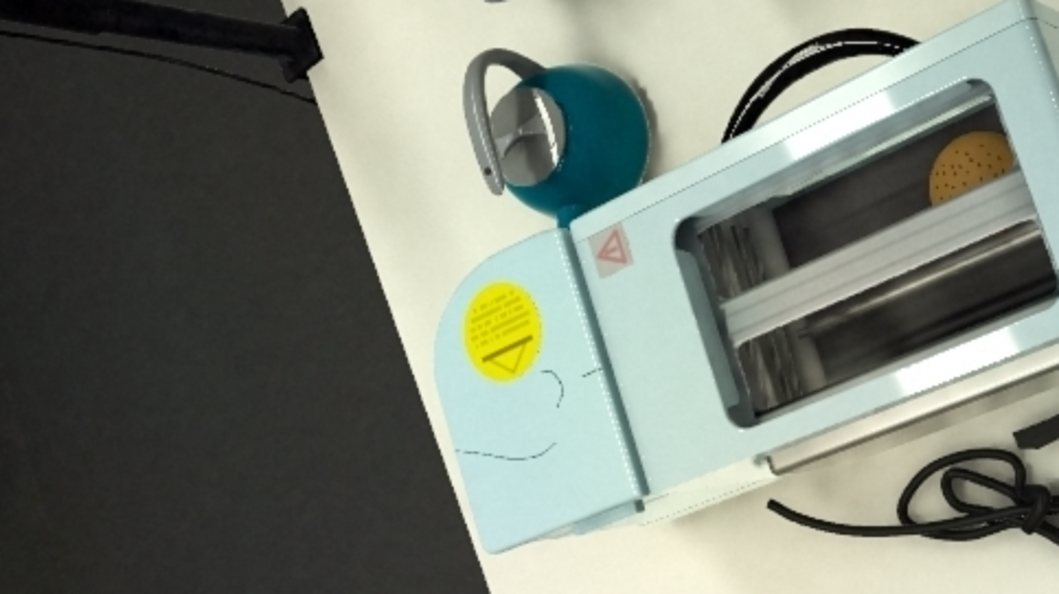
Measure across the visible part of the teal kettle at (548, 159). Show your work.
Actual span ≈ 11.1 cm
Edges: (540, 214), (565, 63)
Apparent span = √((565 - 540)² + (214 - 63)²) = 153 px
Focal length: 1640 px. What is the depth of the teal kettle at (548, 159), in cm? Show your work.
Distance = focal length · actual span / apparent span = 1640 · 11.1 / 153 = 119.0 cm
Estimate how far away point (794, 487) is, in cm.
115.6
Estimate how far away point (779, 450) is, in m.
0.95
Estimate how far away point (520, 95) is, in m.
1.17
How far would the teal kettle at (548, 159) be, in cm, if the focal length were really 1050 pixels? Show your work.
Distance = focal length · actual span / apparent span = 1050 · 11.1 / 153 = 76.2 cm
